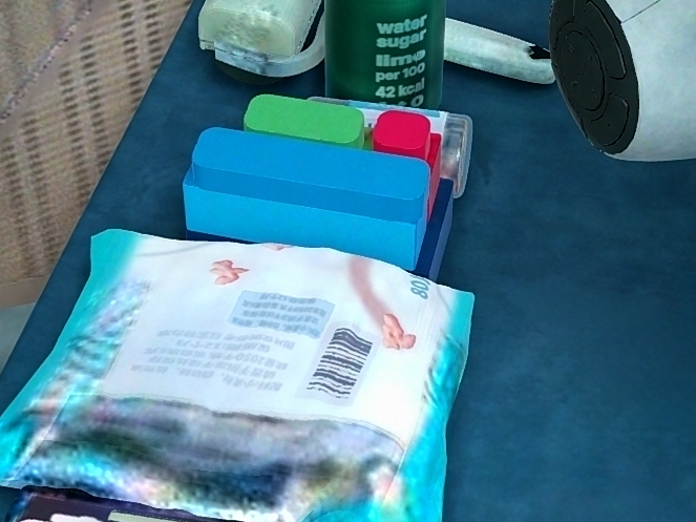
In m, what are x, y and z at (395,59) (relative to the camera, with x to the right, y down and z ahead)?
(0.025, -0.105, 0.957)

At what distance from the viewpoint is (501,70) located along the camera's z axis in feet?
3.361

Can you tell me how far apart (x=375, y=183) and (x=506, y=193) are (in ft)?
0.426

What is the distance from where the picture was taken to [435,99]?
99.6cm

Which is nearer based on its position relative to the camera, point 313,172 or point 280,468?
point 280,468

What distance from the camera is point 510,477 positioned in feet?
2.767

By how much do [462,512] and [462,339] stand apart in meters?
0.081

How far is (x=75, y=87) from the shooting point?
1.678m

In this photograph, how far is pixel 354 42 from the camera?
37.55 inches

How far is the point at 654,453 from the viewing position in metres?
0.853

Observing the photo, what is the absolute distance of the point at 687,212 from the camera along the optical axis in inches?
37.93

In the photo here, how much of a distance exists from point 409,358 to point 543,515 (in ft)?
0.304

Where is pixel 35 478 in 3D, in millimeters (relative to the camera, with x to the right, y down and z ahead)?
(-140, 97, 824)

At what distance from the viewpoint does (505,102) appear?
1024mm

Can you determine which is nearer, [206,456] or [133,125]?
[206,456]

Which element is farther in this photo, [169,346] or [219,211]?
[219,211]

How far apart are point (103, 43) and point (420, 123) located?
810 mm

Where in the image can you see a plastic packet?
(228,385)
